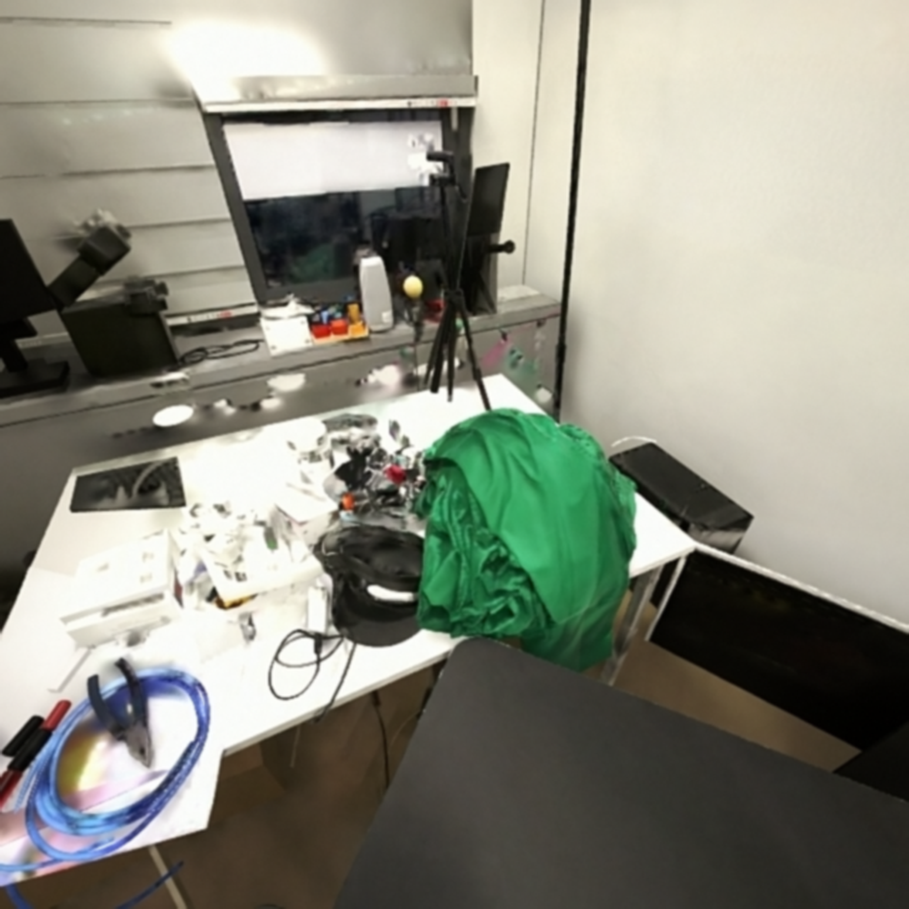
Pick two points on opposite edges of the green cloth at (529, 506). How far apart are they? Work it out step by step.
Actual span ≈ 40.7 cm
Opposite edges: (496, 639), (552, 419)
Span in the image = √((552 − 496)² + (639 − 419)²) = 227 px
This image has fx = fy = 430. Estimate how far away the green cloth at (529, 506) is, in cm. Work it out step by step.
Depth = focal length × actual span / span in the image = 430 × 40.7 / 227 = 77.1 cm
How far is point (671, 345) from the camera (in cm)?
150.3
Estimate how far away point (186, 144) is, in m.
1.348
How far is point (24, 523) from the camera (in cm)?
140.8
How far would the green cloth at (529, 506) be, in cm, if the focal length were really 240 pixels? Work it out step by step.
Depth = focal length × actual span / span in the image = 240 × 40.7 / 227 = 43.0 cm
